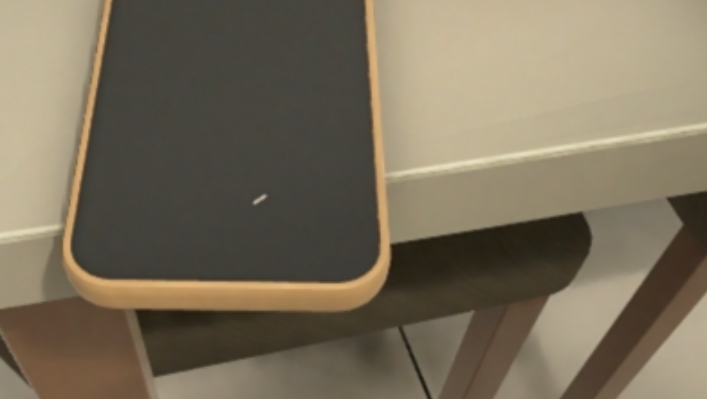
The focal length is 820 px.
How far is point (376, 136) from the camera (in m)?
0.204
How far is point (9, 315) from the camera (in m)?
0.300
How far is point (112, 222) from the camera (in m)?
0.188
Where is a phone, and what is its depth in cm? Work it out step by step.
Location: (271, 91)
Opposite edges: (86, 100), (378, 100)
Span in pixels = 378 − 86 = 292 px
True span ≈ 7.4 cm
Depth = focal length × true span ÷ span in pixels = 820 × 7.4 ÷ 292 = 20.8 cm
